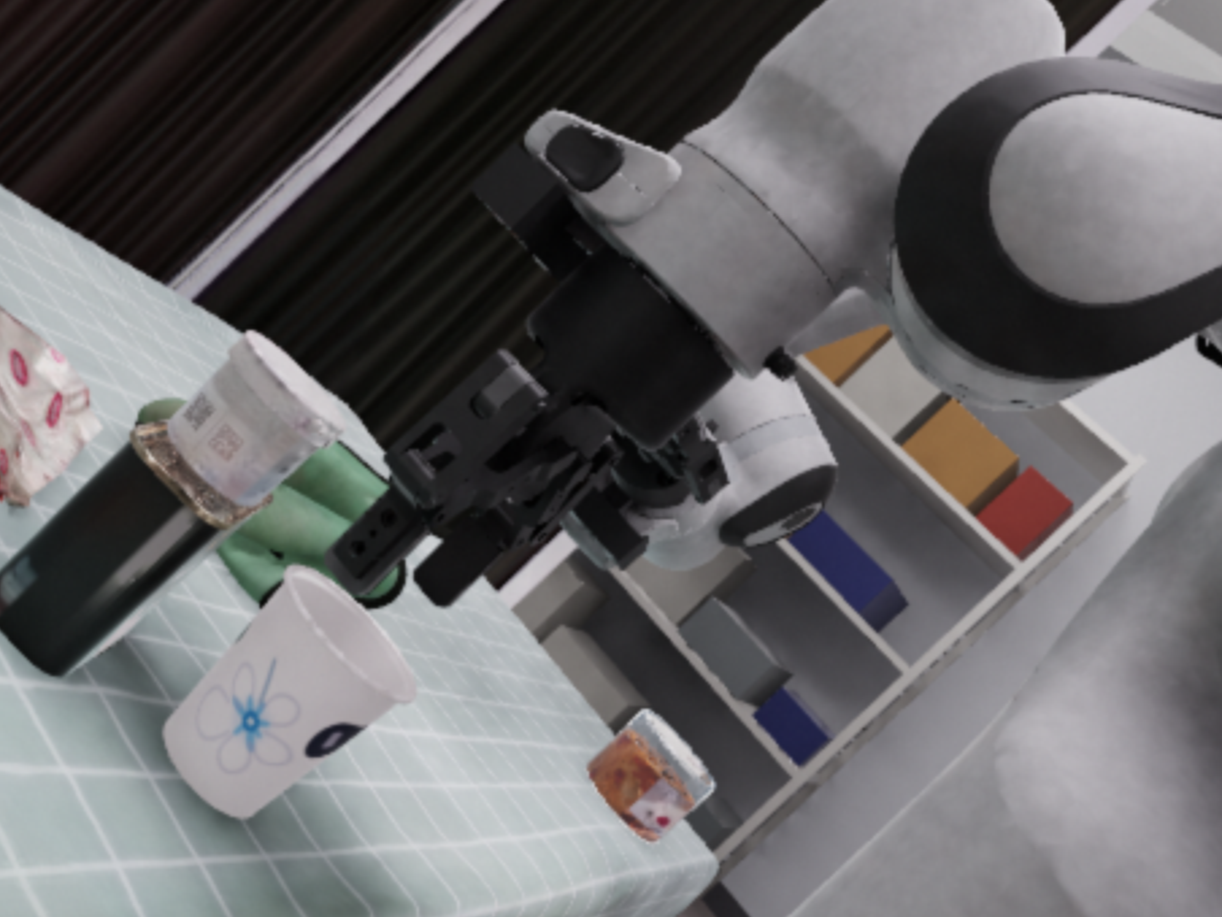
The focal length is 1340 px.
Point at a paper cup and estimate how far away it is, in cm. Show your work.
Location: (255, 720)
Opposite edges: (194, 791), (370, 615)
Size in pixels = √((370 - 194)² + (791 - 615)²) = 249 px
Physical size ≈ 10.1 cm
Depth = focal length × physical size / size in pixels = 1340 × 10.1 / 249 = 54.4 cm
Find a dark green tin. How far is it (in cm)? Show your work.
Location: (50, 615)
Opposite edges: (18, 649), (180, 487)
Size in pixels = √((180 - 18)² + (649 - 487)²) = 229 px
Physical size ≈ 8.5 cm
Depth = focal length × physical size / size in pixels = 1340 × 8.5 / 229 = 49.7 cm
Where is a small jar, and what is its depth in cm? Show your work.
Location: (214, 417)
Opposite edges: (193, 395), (281, 482)
Size in pixels = √((281 - 193)² + (482 - 395)²) = 124 px
Physical size ≈ 4.7 cm
Depth = focal length × physical size / size in pixels = 1340 × 4.7 / 124 = 50.8 cm
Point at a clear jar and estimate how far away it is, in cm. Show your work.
Location: (663, 802)
Opposite edges: (604, 746), (673, 827)
Size in pixels = √((673 - 604)² + (827 - 746)²) = 106 px
Physical size ≈ 8.0 cm
Depth = focal length × physical size / size in pixels = 1340 × 8.0 / 106 = 101.1 cm
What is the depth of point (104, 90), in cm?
117.8
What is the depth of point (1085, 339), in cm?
39.5
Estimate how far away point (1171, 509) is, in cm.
39.4
